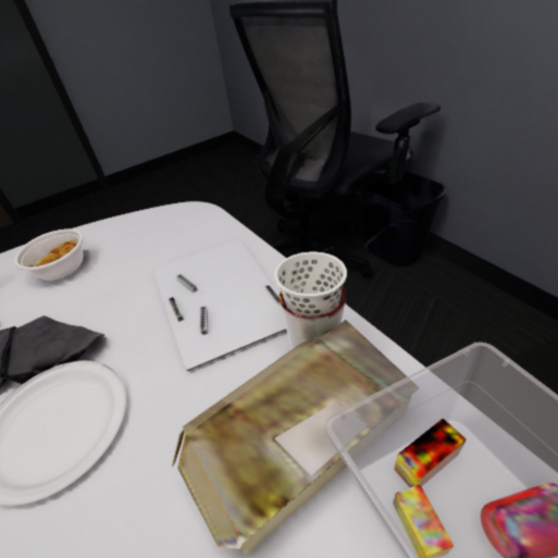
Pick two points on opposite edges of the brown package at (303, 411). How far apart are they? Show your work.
Actual size: about 27.4 cm
Edges: (196, 506), (376, 347)
Size in pixels = sqrt((376 - 196)^2 + (506 - 347)^2) = 240 px
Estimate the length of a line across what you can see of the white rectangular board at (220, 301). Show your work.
Actual size: about 19.3 cm
Edges: (169, 320), (269, 283)
Size in pixels = sqrt((269 - 169)^2 + (320 - 283)^2) = 107 px
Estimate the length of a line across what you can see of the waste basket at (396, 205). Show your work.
Actual size: about 34.6 cm
Edges: (361, 201), (430, 229)
Size in pixels = sqrt((430 - 361)^2 + (229 - 201)^2) = 74 px
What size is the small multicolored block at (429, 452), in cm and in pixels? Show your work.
Actual size: about 7.9 cm
Edges: (401, 477), (456, 430)
Size in pixels = sqrt((456 - 401)^2 + (477 - 430)^2) = 72 px
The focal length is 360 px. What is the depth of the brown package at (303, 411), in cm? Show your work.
Distance from the camera = focal length * actual size / size in pixels = 360 * 27.4 / 240 = 41.1 cm
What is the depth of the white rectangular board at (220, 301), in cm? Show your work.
Distance from the camera = focal length * actual size / size in pixels = 360 * 19.3 / 107 = 64.9 cm
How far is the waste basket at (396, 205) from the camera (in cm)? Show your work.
Distance from the camera = focal length * actual size / size in pixels = 360 * 34.6 / 74 = 168.3 cm
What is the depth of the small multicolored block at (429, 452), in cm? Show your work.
Distance from the camera = focal length * actual size / size in pixels = 360 * 7.9 / 72 = 39.5 cm
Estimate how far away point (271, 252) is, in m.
0.752
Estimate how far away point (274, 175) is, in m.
1.536
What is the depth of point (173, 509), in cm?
42.1
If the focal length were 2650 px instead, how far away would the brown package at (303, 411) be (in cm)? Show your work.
Distance from the camera = focal length * actual size / size in pixels = 2650 * 27.4 / 240 = 302.5 cm
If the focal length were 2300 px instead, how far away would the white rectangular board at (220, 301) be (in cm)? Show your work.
Distance from the camera = focal length * actual size / size in pixels = 2300 * 19.3 / 107 = 414.9 cm
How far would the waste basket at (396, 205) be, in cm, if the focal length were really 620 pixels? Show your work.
Distance from the camera = focal length * actual size / size in pixels = 620 * 34.6 / 74 = 289.9 cm
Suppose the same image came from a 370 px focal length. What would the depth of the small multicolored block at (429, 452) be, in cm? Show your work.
Distance from the camera = focal length * actual size / size in pixels = 370 * 7.9 / 72 = 40.6 cm
